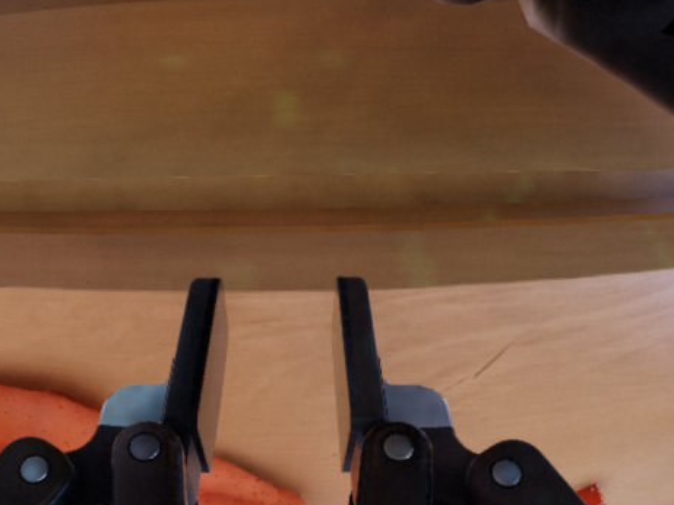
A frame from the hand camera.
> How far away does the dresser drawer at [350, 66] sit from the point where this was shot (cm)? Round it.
The camera is 28 centimetres from the dresser drawer at [350, 66].
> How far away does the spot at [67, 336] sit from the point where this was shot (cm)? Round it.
The camera is 20 centimetres from the spot at [67, 336].
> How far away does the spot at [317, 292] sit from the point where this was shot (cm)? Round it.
The camera is 19 centimetres from the spot at [317, 292].
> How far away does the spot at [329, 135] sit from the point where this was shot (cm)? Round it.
The camera is 23 centimetres from the spot at [329, 135].
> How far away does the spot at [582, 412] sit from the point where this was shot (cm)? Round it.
The camera is 26 centimetres from the spot at [582, 412].
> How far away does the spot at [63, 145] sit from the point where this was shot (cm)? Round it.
The camera is 22 centimetres from the spot at [63, 145].
